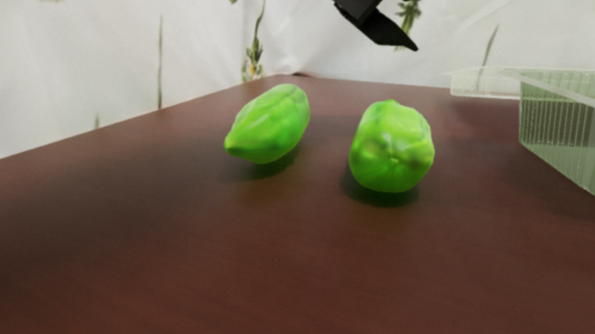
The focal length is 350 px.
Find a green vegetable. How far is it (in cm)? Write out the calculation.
Location: (266, 117)
Endpoints: (241, 109), (300, 138)
Apparent size = √((300 − 241)² + (138 − 109)²) = 66 px
Actual size ≈ 4.7 cm
Depth = focal length × actual size / apparent size = 350 × 4.7 / 66 = 24.9 cm
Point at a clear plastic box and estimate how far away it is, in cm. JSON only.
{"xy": [557, 130], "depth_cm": 24.2}
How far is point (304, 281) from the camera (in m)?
0.148
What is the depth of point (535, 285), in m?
0.145
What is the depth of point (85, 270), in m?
0.154
